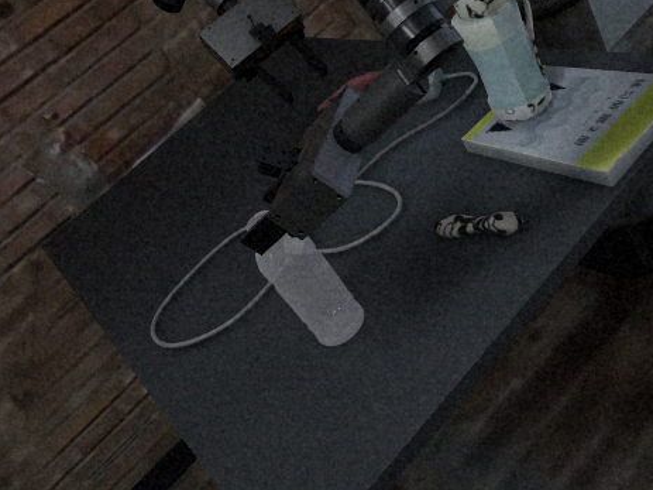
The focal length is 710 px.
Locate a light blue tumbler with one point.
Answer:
(501, 50)

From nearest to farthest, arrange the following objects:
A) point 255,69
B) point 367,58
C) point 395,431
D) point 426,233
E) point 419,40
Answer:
point 419,40 → point 395,431 → point 426,233 → point 255,69 → point 367,58

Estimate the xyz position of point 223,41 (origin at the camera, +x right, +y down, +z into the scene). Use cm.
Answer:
(-15.8, -31.5, 109.3)

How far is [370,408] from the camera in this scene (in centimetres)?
80.2

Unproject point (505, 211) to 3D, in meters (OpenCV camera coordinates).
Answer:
(0.232, -0.043, 0.910)

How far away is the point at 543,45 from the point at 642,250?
46.6 centimetres

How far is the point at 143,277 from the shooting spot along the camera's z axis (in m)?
1.314

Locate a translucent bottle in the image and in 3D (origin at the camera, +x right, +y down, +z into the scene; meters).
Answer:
(323,308), at (-0.002, 0.075, 0.862)

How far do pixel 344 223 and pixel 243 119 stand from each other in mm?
619

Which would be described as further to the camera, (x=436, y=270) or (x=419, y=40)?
(x=436, y=270)

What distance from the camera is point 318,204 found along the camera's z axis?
66.2 centimetres

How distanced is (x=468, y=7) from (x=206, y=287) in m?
0.598

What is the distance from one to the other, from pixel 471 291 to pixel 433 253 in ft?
0.332

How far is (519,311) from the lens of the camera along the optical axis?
784 millimetres

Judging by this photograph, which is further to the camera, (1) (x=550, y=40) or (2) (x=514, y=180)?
(1) (x=550, y=40)

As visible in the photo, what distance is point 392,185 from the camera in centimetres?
109.2

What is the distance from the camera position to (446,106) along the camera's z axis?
3.856 feet

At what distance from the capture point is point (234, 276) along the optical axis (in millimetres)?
1150

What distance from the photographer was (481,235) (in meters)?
0.902
